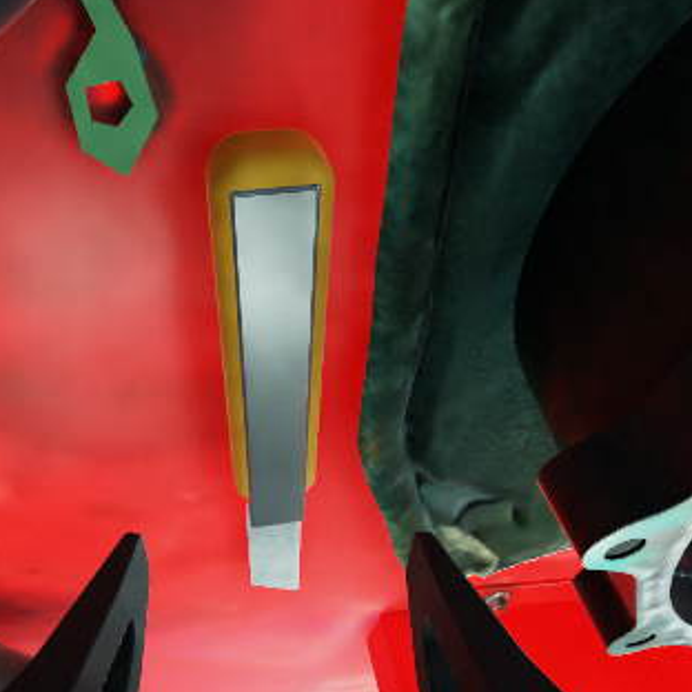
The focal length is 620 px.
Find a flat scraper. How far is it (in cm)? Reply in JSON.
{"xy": [285, 196], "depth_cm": 11.3}
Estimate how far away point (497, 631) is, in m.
0.09
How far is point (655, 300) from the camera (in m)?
0.10
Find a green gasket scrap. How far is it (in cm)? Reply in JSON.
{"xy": [116, 60], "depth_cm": 10.5}
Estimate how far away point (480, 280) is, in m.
0.14
